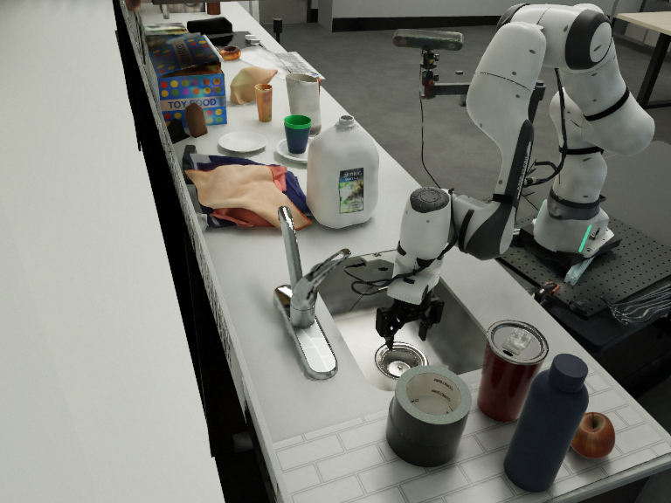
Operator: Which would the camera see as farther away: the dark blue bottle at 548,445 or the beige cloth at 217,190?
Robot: The beige cloth
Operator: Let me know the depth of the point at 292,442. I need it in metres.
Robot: 0.86m
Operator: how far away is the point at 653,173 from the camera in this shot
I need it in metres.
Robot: 1.99m
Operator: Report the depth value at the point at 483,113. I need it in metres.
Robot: 1.02m
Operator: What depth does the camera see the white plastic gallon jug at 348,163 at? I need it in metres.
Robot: 1.26m
